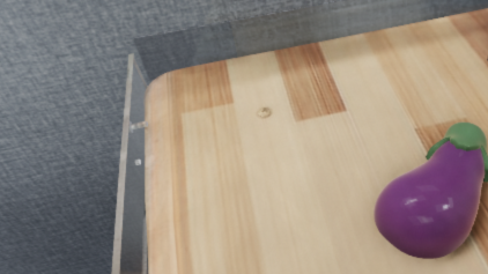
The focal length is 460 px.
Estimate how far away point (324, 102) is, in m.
0.266
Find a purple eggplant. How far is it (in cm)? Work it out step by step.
Location: (416, 199)
Edges: (417, 166), (472, 226)
Apparent span = √((472 − 417)² + (226 − 166)²) = 81 px
Actual span ≈ 3.5 cm
Depth = focal length × actual span ÷ apparent span = 460 × 3.5 ÷ 81 = 19.9 cm
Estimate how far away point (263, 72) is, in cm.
28.7
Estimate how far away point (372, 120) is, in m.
0.253
